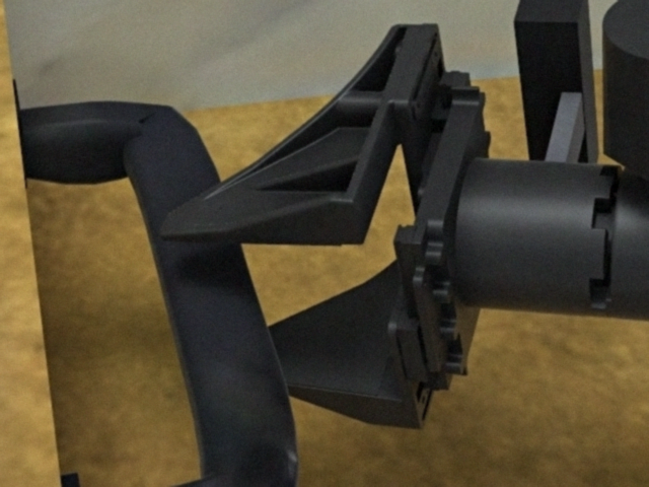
[request] Let me know the depth of the spot at (598, 161).
[reply] 0.858 meters.
[request] How far does the camera sit from the spot at (261, 240)?
[reply] 0.530 meters.
[request] Work out how far the spot at (121, 372) is from the spot at (598, 161).
[reply] 0.305 meters.
[request] Estimate the camera's range to the spot at (558, 199).
[reply] 0.537 meters.
[request] Along the viewing direction, how far away is the spot at (121, 372)?
[reply] 0.733 meters.
[request] how far away is the spot at (558, 199) from the spot at (237, 189)
[reply] 0.116 meters.
